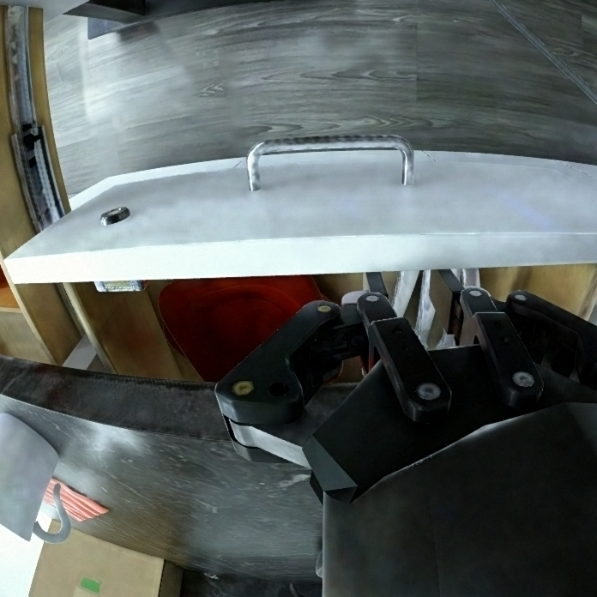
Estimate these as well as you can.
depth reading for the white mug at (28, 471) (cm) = 18
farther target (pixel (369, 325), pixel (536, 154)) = pixel (536, 154)
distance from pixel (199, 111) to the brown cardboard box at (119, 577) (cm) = 113
